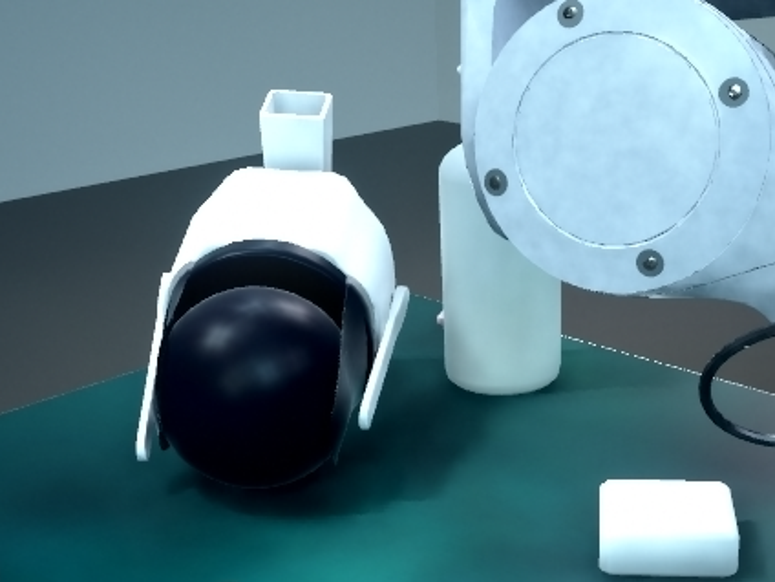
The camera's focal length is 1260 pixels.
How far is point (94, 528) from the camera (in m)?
0.57
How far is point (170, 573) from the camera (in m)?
0.54
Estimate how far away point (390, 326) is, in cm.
64.1
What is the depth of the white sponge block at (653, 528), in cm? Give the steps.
Actual size: about 5.7 cm
Opposite edges: (599, 528), (736, 528)
Size in pixels = 736 - 599 = 137 px
Distance = focal length * actual size / size in pixels = 1260 * 5.7 / 137 = 52.4 cm
